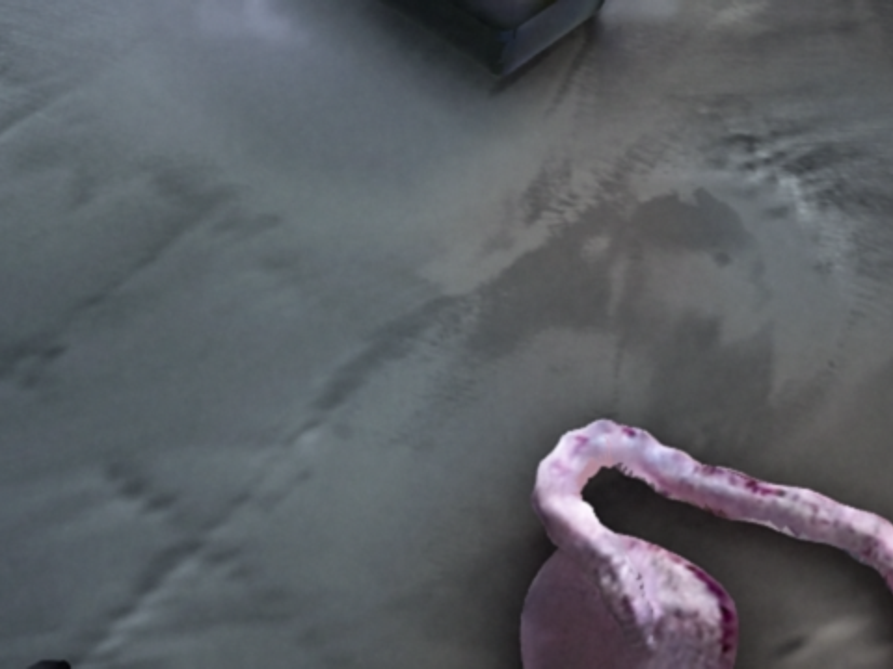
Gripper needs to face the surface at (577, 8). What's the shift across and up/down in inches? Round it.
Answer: right: 1, up: 2
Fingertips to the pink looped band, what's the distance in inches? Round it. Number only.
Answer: 2
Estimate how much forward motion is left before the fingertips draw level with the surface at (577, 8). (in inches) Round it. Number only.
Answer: 7
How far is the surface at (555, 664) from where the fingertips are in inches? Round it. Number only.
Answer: 2
